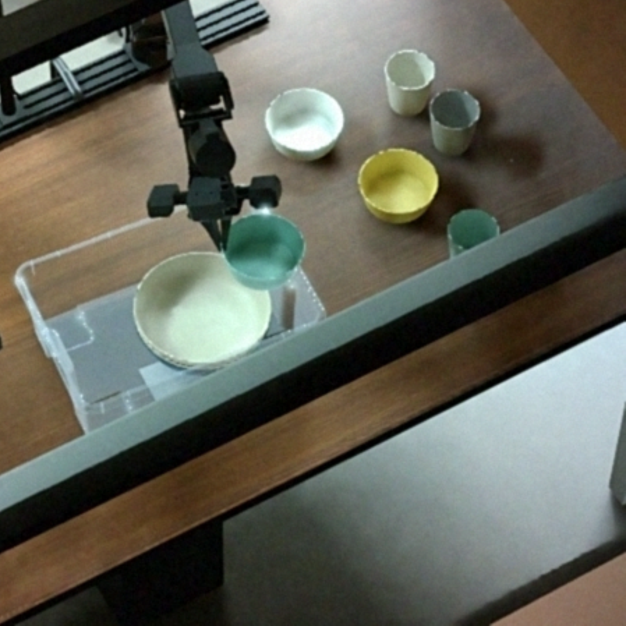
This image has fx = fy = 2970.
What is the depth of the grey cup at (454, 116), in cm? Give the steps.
Actual span: about 10.0 cm
Edge pixels: (454, 89), (454, 154)
Span in the image = 154 - 89 = 65 px
Depth = focal length * actual span / span in the image = 2970 * 10.0 / 65 = 456.9 cm
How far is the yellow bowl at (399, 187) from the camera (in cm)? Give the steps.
Actual span: about 12.1 cm
Edge pixels: (362, 168), (430, 202)
Span in the image = sqrt((430 - 362)^2 + (202 - 168)^2) = 76 px
Depth = focal length * actual span / span in the image = 2970 * 12.1 / 76 = 472.9 cm
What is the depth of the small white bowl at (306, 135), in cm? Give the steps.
Actual span: about 11.8 cm
Edge pixels: (266, 124), (342, 124)
Span in the image = 342 - 266 = 76 px
Depth = focal length * actual span / span in the image = 2970 * 11.8 / 76 = 461.1 cm
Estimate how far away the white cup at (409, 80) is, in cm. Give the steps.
Actual span: about 10.1 cm
Edge pixels: (409, 50), (409, 115)
Span in the image = 115 - 50 = 65 px
Depth = focal length * actual span / span in the image = 2970 * 10.1 / 65 = 461.5 cm
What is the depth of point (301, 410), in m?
4.334
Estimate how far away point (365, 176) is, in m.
4.530
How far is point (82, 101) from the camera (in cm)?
463.9
